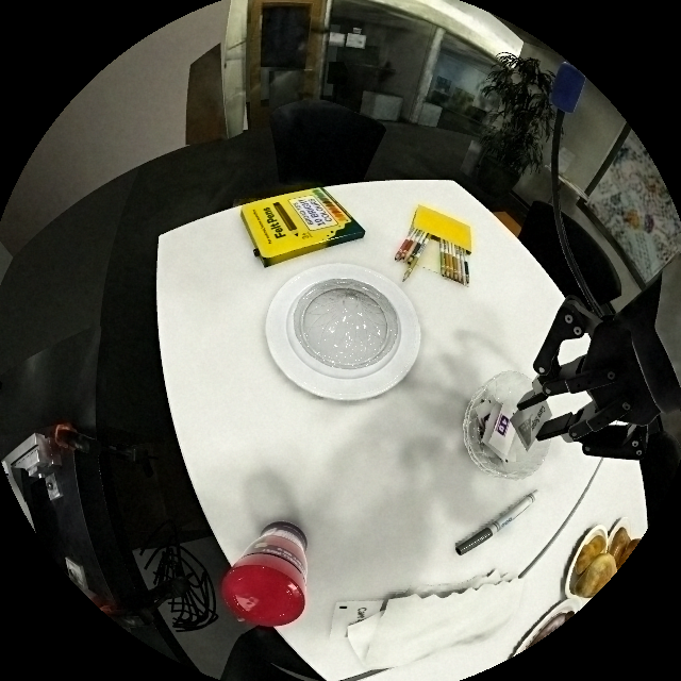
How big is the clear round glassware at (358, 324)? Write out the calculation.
Real size ≈ 12.5 cm
Endpoints: (293, 324), (397, 324)
Apparent size = 397 - 293 = 104 px
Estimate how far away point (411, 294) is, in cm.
34.0
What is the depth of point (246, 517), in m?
0.195
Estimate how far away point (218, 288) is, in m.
0.313
